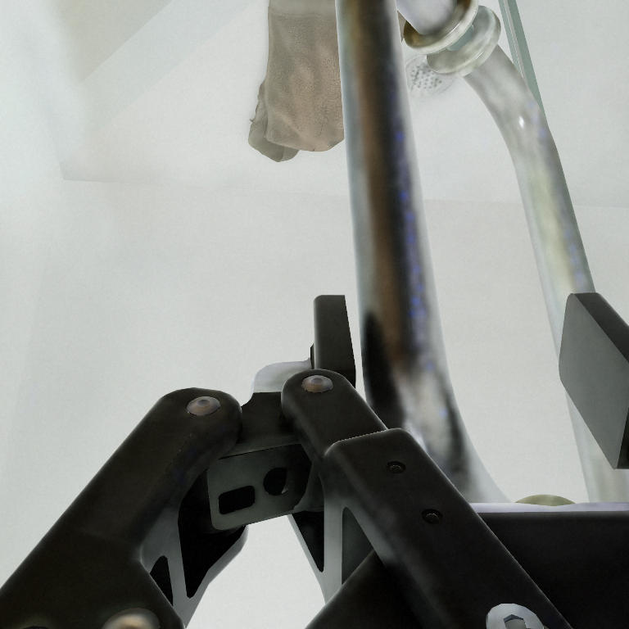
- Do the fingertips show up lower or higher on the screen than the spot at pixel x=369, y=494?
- Higher
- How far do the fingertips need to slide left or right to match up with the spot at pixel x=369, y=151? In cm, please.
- Left: 1.7 cm
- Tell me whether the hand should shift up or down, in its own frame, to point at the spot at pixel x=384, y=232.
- Up
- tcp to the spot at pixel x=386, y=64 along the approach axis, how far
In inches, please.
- 2.3 in
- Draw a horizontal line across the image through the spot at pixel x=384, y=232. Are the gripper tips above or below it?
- Below
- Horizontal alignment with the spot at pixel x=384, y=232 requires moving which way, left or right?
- Left
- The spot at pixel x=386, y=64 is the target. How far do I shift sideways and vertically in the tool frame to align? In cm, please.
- Left: 1.1 cm, up: 5.2 cm
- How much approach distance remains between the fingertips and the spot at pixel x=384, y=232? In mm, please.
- 9 mm
